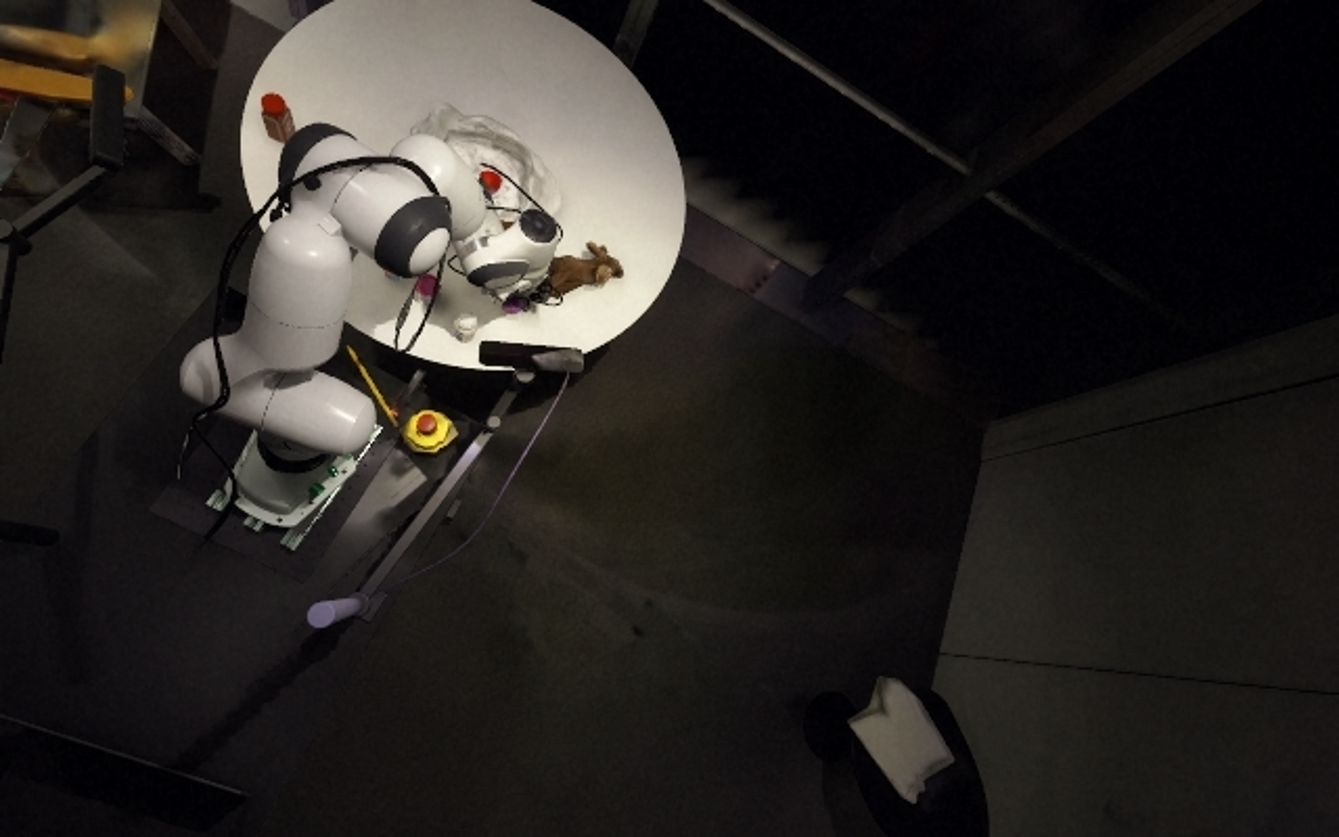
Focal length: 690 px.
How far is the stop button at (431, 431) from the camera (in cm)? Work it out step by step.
Actual size: about 9.6 cm
Opposite edges: (412, 451), (447, 416)
Size in the image = sqrt((447 - 412)^2 + (451 - 416)^2) = 49 px
Distance = focal length * actual size / size in the image = 690 * 9.6 / 49 = 135.2 cm
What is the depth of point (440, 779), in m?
1.926
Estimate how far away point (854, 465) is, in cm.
266.4
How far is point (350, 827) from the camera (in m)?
1.827
